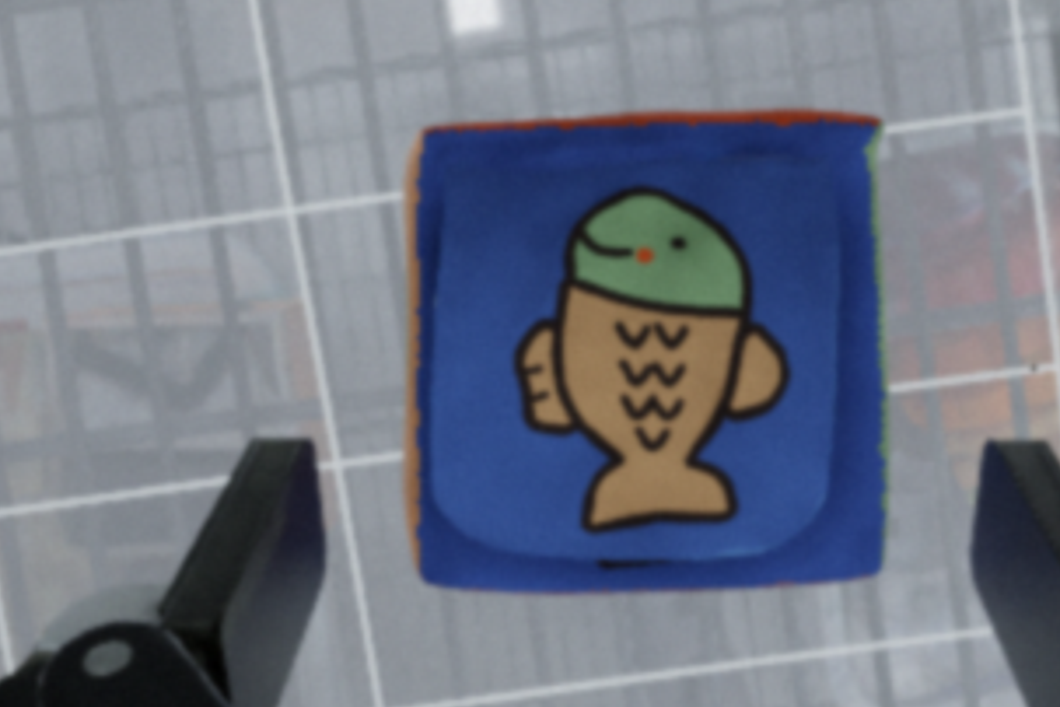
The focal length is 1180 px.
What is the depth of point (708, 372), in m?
0.181
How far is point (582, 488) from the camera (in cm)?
18.4
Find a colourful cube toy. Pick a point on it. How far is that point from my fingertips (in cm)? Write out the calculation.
Where the fingertips would meet: at (648, 446), depth ≈ 16.6 cm
Colourful cube toy: at (561, 446), depth ≈ 18.2 cm
Ahead = object depth - fingertip depth = 18.2 - 16.6 = 1.6 cm
Right of the fingertips ≈ -1.3 cm
Down from the fingertips ≈ 0.3 cm
Distance = √(ahead² + right² + down²) = √(1.6² + (-1.3)² + 0.3²) = 2.1 cm
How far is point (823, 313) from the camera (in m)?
0.183
